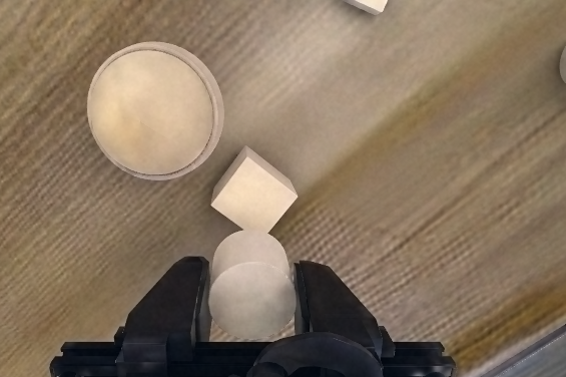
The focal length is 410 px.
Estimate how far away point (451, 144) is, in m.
0.209
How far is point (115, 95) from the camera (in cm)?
12.6
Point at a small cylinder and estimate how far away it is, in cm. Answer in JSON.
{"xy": [251, 256], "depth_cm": 13.0}
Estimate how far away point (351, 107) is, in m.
0.201
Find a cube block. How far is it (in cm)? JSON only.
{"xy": [248, 196], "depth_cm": 18.6}
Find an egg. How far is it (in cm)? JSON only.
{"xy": [162, 135], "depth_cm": 13.0}
